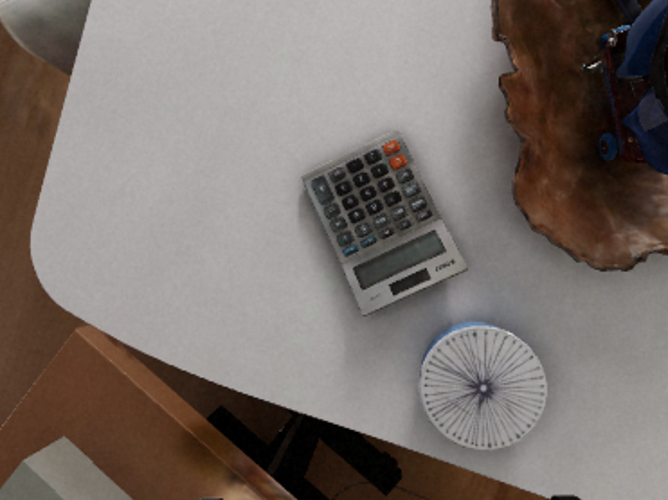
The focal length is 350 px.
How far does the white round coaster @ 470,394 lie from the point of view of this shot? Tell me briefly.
Approximately 278 mm.
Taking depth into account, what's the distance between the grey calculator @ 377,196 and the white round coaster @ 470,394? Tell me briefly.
Roughly 185 mm in a straight line.
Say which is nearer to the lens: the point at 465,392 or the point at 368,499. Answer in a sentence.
That would be the point at 465,392.
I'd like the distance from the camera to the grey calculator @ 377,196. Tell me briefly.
309 mm, roughly.
